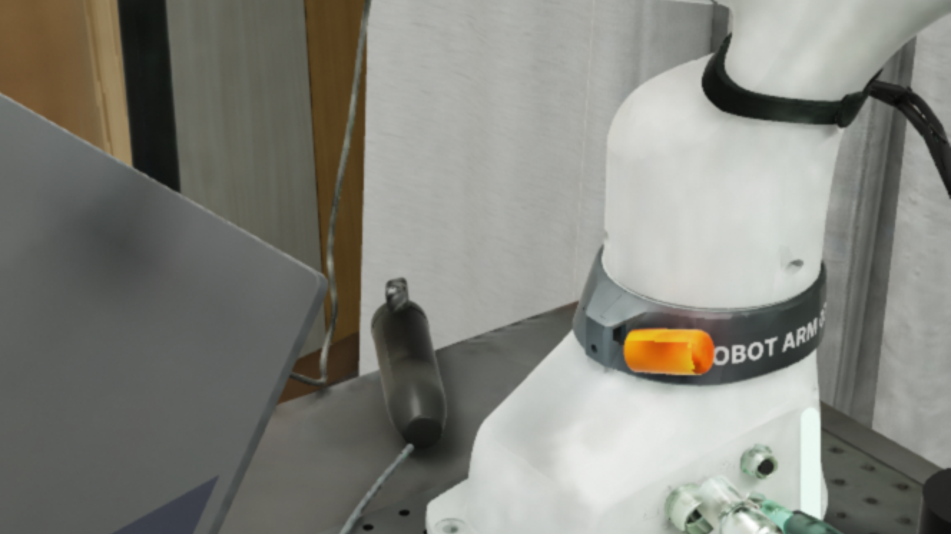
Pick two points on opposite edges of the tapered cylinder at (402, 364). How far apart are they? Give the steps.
Physical size ≈ 3.9 cm
Opposite edges: (379, 369), (436, 358)
Size in pixels = √((436 - 379)² + (369 - 358)²) = 58 px
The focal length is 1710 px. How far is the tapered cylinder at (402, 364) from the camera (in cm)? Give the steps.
Depth = focal length · physical size / size in pixels = 1710 · 3.9 / 58 = 115.0 cm
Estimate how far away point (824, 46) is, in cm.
75.4
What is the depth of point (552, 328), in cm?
123.8
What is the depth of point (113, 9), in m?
2.245
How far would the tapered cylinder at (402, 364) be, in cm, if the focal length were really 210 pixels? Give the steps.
Depth = focal length · physical size / size in pixels = 210 · 3.9 / 58 = 14.1 cm
